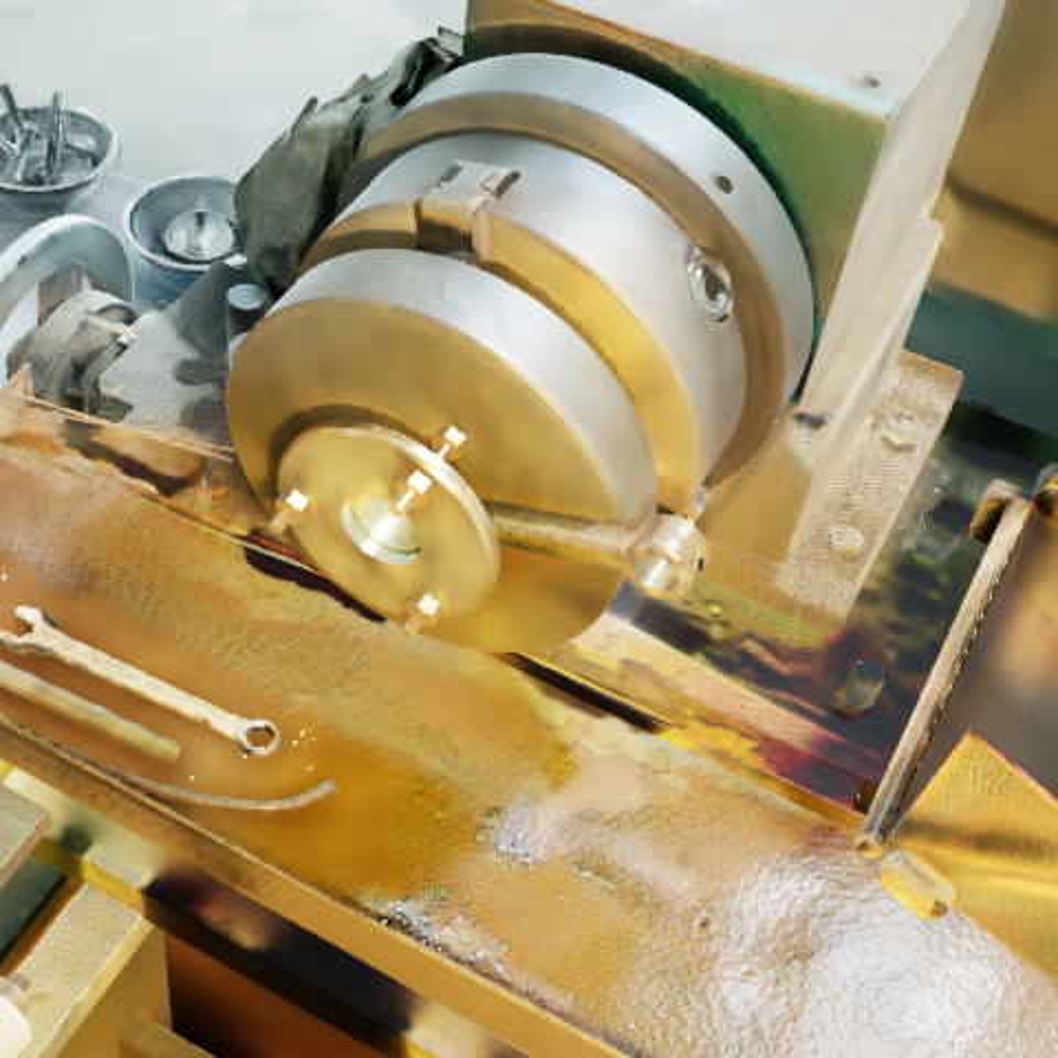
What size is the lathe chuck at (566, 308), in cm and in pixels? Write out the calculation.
Real span ≈ 19.2 cm
Opposite edges: (374, 610), (694, 109)
Apparent span = √((694 − 374)² + (610 − 109)²) = 594 px
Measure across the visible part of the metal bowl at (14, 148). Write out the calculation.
Real span ≈ 15.8 cm
Opposite edges: (6, 204), (63, 96)
Apparent span = √((63 − 6)² + (204 − 96)²) = 122 px
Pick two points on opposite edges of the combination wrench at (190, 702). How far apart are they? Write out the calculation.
Real span ≈ 11.6 cm
Opposite edges: (30, 632), (279, 742)
Apparent span = √((279 − 30)² + (742 − 632)²) = 272 px
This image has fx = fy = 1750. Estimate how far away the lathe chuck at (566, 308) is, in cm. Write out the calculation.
Distance from the camera = focal length × real span ÷ apparent span = 1750 × 19.2 ÷ 594 = 56.6 cm
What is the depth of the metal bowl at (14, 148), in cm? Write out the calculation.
Distance from the camera = focal length × real span ÷ apparent span = 1750 × 15.8 ÷ 122 = 226.6 cm
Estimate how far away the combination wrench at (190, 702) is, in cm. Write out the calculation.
Distance from the camera = focal length × real span ÷ apparent span = 1750 × 11.6 ÷ 272 = 74.6 cm
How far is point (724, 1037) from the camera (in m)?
0.634
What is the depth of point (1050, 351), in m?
0.875
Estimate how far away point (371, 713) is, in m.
0.720
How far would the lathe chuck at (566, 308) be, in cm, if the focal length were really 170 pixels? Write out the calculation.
Distance from the camera = focal length × real span ÷ apparent span = 170 × 19.2 ÷ 594 = 5.5 cm
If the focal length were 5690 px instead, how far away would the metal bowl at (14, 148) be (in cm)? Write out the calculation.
Distance from the camera = focal length × real span ÷ apparent span = 5690 × 15.8 ÷ 122 = 736.9 cm
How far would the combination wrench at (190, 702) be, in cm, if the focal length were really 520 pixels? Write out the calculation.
Distance from the camera = focal length × real span ÷ apparent span = 520 × 11.6 ÷ 272 = 22.2 cm
